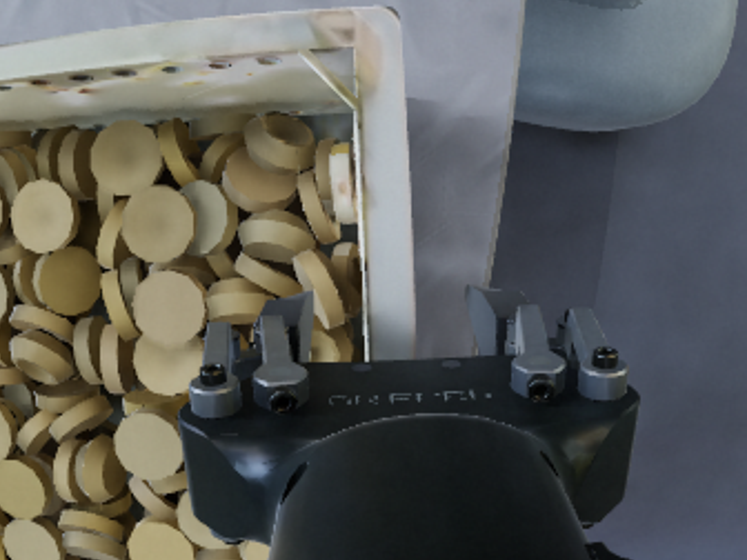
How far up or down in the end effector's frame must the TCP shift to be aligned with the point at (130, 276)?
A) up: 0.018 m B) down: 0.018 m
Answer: B)
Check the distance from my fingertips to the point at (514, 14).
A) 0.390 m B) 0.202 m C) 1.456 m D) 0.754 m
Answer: B)
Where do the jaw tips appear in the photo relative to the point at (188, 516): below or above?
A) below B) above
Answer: B)
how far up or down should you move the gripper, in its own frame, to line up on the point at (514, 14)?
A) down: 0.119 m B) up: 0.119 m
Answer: B)
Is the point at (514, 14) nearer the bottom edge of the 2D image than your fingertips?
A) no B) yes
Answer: A)
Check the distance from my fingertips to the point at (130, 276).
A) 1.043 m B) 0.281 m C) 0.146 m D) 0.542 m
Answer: C)
